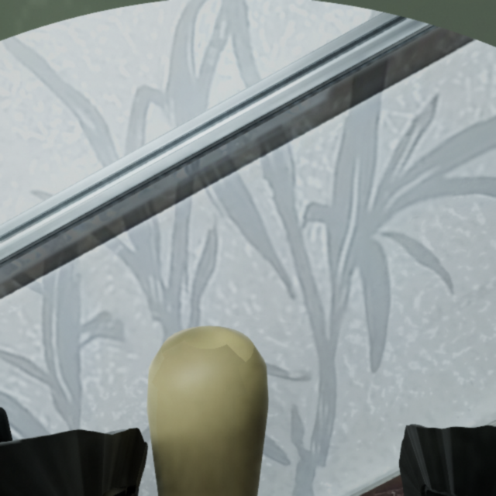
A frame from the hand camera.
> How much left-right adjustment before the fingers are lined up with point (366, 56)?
100 mm right
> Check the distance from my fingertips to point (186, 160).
398 mm
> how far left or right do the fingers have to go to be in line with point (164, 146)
81 mm left
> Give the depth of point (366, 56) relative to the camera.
460 mm
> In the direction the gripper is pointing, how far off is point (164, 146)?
374 mm
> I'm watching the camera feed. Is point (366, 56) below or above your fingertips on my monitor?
above
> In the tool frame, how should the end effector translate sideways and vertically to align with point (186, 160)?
62 mm left, 99 mm up
